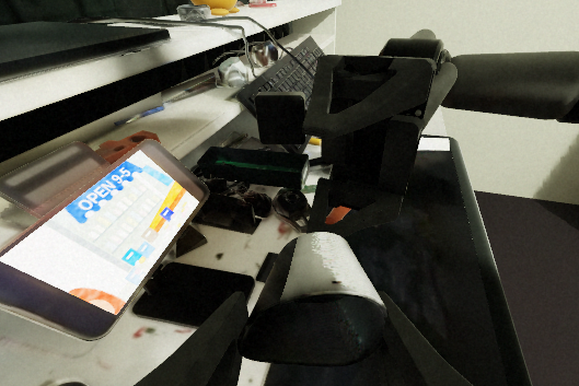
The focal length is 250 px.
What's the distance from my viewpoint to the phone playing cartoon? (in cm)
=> Depth: 18.2 centimeters.
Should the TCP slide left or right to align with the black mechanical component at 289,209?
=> left
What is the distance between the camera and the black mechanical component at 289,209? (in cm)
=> Somewhere near 35.6 centimeters.
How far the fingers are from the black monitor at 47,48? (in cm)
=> approx 24.8 centimeters
